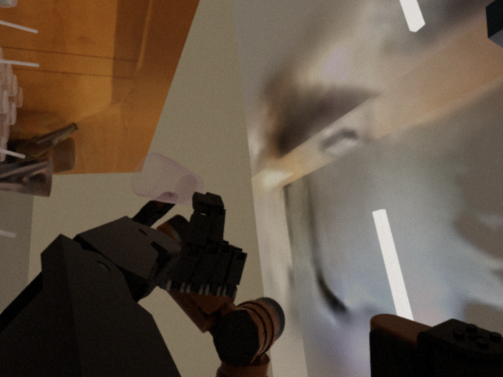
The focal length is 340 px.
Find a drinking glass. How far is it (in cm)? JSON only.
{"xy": [157, 178], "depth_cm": 51.5}
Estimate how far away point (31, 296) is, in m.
0.075
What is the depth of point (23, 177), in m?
0.891
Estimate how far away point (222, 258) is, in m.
0.516
